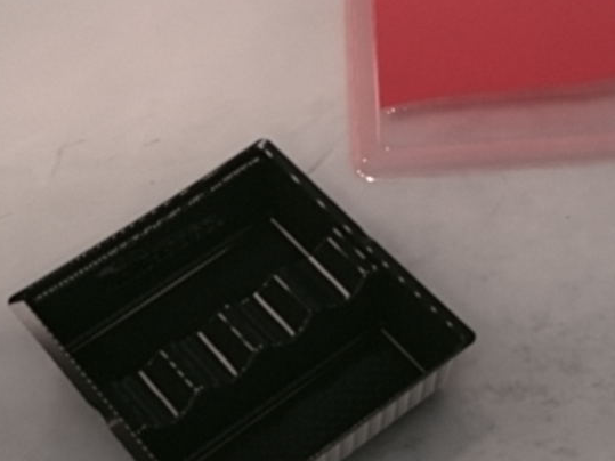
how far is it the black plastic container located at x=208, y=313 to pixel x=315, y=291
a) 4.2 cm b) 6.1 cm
b)
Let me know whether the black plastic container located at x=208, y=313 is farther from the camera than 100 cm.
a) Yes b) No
b)
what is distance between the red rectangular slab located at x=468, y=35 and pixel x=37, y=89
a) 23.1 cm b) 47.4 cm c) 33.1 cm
a)
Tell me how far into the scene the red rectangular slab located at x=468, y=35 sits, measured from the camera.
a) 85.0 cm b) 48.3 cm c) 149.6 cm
a)
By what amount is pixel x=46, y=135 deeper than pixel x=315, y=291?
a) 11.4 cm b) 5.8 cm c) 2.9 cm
a)
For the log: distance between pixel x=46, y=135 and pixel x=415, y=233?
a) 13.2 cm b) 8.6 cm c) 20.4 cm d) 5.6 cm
c)
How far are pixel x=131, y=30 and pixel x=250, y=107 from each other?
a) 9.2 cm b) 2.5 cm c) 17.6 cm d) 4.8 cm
a)
